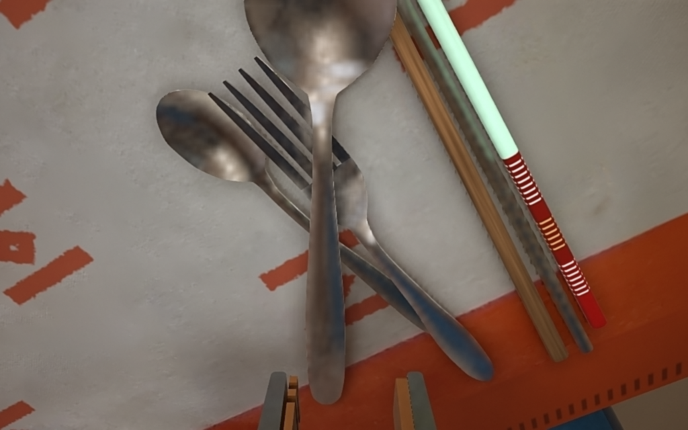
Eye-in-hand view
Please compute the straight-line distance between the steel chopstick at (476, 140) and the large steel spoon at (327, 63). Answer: Somewhere around 54 millimeters.
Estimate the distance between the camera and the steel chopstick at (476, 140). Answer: 160 millimeters, roughly.
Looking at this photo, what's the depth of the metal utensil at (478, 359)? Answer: The metal utensil at (478, 359) sits about 210 millimeters away.
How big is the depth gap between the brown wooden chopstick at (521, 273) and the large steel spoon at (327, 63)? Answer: by 35 millimeters
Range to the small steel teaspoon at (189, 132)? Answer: Roughly 159 millimeters from the viewpoint.
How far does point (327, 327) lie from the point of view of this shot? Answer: That's 192 millimeters.
